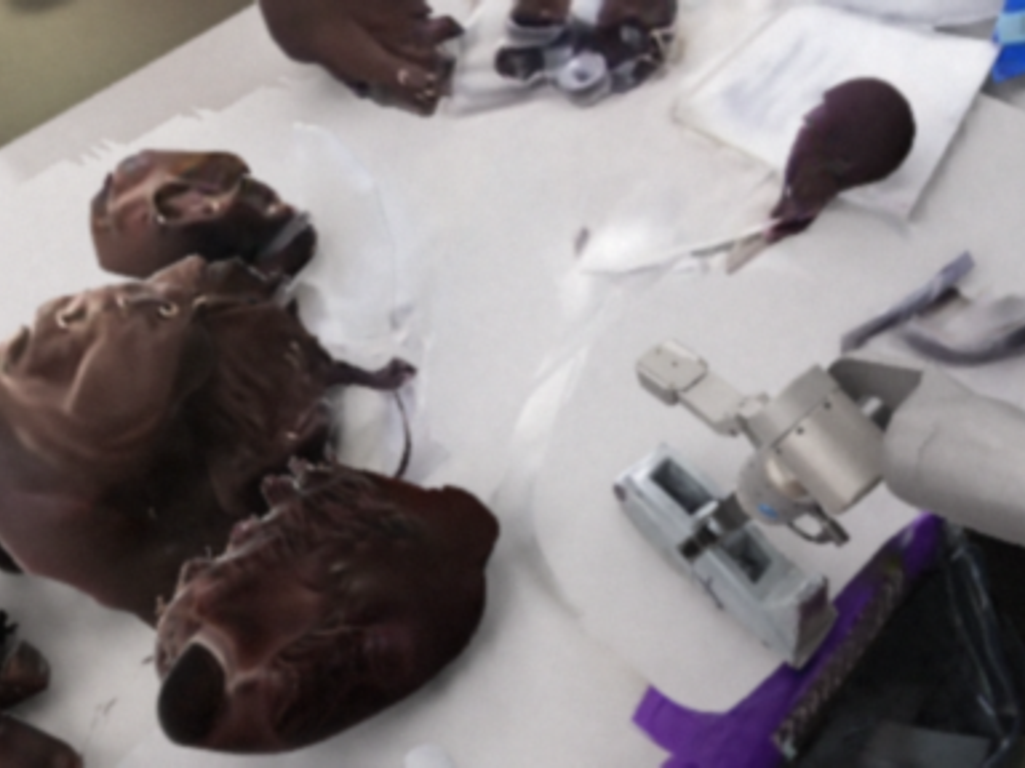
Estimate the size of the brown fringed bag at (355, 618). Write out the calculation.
Actual size ≈ 26.3 cm
Endpoints: (179, 586), (470, 639)
Size in the image = √((470 − 179)² + (639 − 586)²) = 296 px
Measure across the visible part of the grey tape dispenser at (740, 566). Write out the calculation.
Actual size ≈ 23.8 cm
Endpoints: (629, 469), (824, 639)
Size in the image = √((824 − 629)² + (639 − 469)²) = 259 px
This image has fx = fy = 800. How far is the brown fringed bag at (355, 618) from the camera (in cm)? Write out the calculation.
Distance from the camera = focal length × actual size / size in the image = 800 × 26.3 / 296 = 71.1 cm
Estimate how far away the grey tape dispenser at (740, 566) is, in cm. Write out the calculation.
Distance from the camera = focal length × actual size / size in the image = 800 × 23.8 / 259 = 73.5 cm
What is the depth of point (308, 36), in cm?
126.9
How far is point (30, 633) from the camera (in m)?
0.868
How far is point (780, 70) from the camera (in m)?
1.234
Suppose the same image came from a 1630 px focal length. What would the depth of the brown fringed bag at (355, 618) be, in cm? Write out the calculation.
Distance from the camera = focal length × actual size / size in the image = 1630 × 26.3 / 296 = 144.8 cm
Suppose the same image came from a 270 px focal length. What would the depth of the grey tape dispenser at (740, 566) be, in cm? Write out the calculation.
Distance from the camera = focal length × actual size / size in the image = 270 × 23.8 / 259 = 24.8 cm
